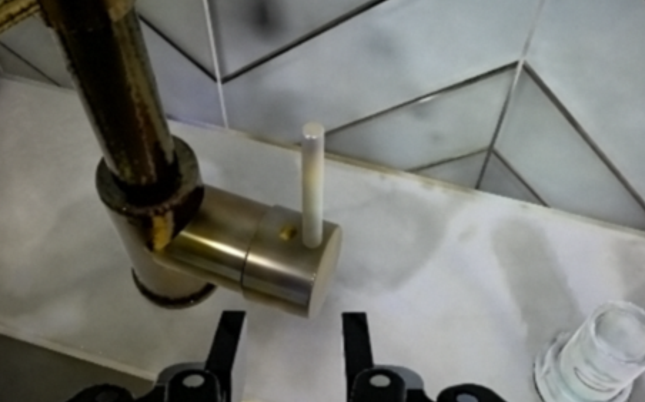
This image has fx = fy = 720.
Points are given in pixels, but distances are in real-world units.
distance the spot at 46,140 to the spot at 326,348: 20.7 centimeters
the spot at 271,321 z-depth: 36.6 centimeters
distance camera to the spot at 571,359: 32.3 centimeters
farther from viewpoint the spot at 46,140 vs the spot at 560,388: the spot at 46,140
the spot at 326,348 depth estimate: 35.9 centimeters
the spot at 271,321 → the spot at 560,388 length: 14.0 centimeters
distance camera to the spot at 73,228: 39.3 centimeters
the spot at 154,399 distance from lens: 16.7 centimeters
